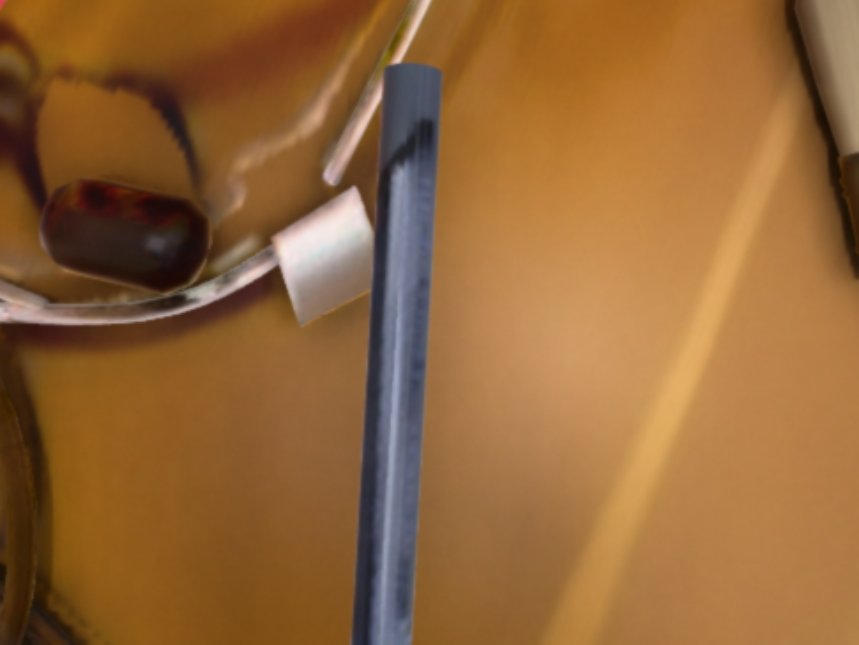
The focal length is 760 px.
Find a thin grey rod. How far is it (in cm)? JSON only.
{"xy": [391, 400], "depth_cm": 8.6}
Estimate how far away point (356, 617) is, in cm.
8.6
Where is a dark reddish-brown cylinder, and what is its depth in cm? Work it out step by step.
Position in the image: (89, 209)
Endpoints: (42, 214), (208, 254)
Size in pixels = √((208 - 42)² + (254 - 214)²) = 171 px
Real size ≈ 3.3 cm
Distance = focal length · real size / size in pixels = 760 · 3.3 / 171 = 14.7 cm
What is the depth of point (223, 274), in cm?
16.5
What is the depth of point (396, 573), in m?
0.085
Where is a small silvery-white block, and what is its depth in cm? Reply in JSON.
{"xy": [317, 273], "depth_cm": 15.9}
